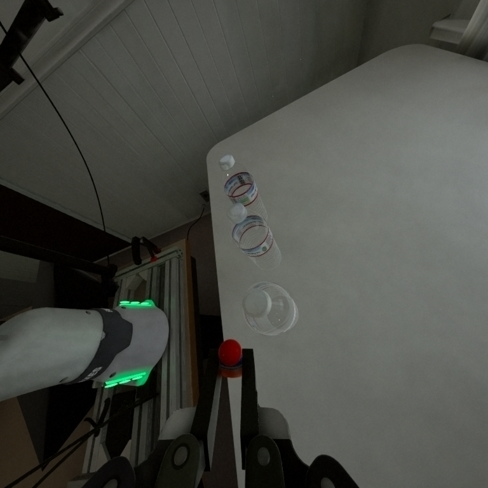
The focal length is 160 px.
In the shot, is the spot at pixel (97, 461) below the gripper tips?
Yes.
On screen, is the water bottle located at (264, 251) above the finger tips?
Yes.
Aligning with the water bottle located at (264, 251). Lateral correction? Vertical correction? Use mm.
42 millimeters right, then 21 millimeters up.
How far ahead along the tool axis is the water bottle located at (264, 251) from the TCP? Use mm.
184 millimeters.
